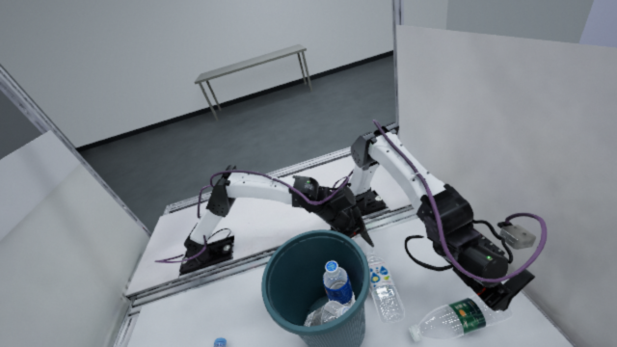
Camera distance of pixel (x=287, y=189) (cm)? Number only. 64.2
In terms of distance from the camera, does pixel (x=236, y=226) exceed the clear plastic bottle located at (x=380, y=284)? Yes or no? yes
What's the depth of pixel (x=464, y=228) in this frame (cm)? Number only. 46.8
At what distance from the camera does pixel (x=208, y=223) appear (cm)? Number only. 77.9
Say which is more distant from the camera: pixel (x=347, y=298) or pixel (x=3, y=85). pixel (x=3, y=85)
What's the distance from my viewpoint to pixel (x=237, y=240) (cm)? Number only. 99.6
